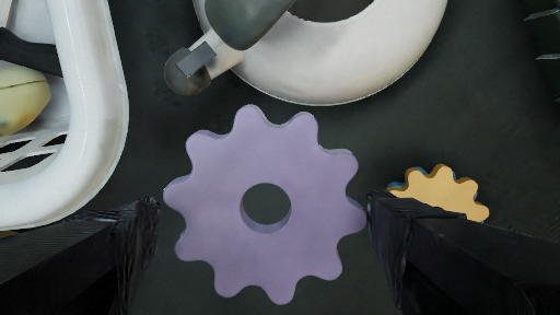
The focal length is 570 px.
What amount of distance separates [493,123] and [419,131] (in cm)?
3.9

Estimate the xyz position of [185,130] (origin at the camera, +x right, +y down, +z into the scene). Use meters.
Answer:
(-0.050, -0.014, 0.301)

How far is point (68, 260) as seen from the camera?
0.098 metres

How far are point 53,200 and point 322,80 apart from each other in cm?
11.8

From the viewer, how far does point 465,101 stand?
29.4 cm

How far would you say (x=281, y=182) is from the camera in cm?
14.4

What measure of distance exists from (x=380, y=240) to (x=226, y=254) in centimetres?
4.0

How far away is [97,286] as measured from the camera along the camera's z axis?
0.124 meters

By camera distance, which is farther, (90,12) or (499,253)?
(90,12)

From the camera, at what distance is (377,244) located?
140mm

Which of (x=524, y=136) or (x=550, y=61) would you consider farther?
(x=524, y=136)

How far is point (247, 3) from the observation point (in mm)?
177

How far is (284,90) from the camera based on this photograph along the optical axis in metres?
0.257

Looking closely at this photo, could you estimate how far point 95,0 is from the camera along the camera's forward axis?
189 millimetres

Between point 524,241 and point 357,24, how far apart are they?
143 millimetres

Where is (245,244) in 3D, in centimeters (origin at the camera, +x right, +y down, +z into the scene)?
(-0.9, 2.3, 14.7)

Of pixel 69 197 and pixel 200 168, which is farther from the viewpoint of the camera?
pixel 69 197
